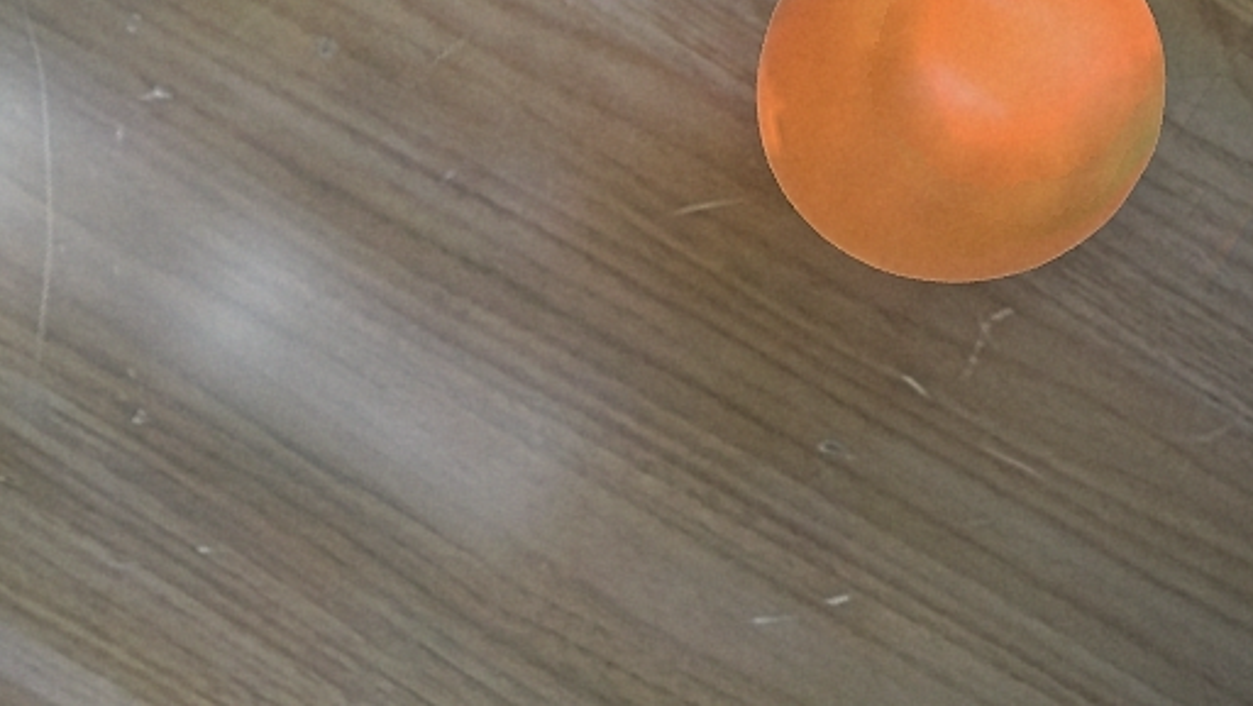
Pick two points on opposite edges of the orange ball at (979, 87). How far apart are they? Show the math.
Real span ≈ 7.2 cm
Edges: (757, 87), (1164, 87)
Span in pixels = 1164 − 757 = 407 px
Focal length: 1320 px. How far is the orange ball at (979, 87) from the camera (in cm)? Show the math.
Depth = focal length × real span ÷ span in pixels = 1320 × 7.2 ÷ 407 = 23.4 cm
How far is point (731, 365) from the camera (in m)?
0.306
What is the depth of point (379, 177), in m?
0.302
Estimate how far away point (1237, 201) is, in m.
0.309
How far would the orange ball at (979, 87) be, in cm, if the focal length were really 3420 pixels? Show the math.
Depth = focal length × real span ÷ span in pixels = 3420 × 7.2 ÷ 407 = 60.5 cm
